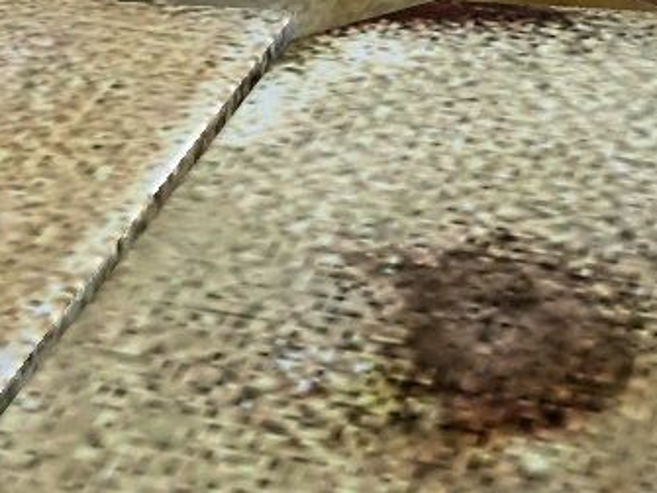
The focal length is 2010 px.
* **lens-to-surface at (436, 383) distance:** 0.123 m
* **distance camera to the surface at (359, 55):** 0.164 m
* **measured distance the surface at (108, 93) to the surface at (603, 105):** 0.039 m
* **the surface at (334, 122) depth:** 0.154 m
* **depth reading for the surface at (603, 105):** 0.157 m
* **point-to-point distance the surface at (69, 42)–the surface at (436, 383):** 0.057 m
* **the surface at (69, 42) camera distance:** 0.165 m
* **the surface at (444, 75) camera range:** 0.161 m
